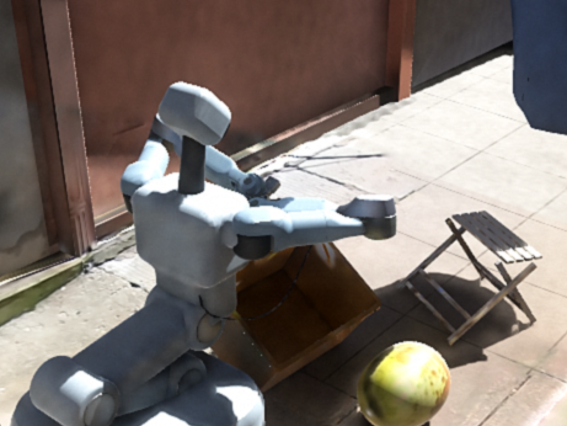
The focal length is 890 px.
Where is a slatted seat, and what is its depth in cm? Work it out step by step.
Location: (509, 250)
Endpoints: (445, 327), (517, 236)
Apparent span = sqrt((517 - 445)**2 + (327 - 236)**2) = 116 px
Actual span ~ 41.1 cm
Depth = focal length * actual span / apparent span = 890 * 41.1 / 116 = 315.3 cm
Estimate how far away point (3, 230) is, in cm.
330.1
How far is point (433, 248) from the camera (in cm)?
367.4
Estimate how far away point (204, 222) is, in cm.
226.4
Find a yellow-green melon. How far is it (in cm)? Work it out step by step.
Location: (411, 369)
Endpoints: (370, 421), (437, 353)
Apparent span = sqrt((437 - 370)**2 + (421 - 353)**2) = 95 px
Actual span ~ 29.3 cm
Depth = focal length * actual span / apparent span = 890 * 29.3 / 95 = 274.5 cm
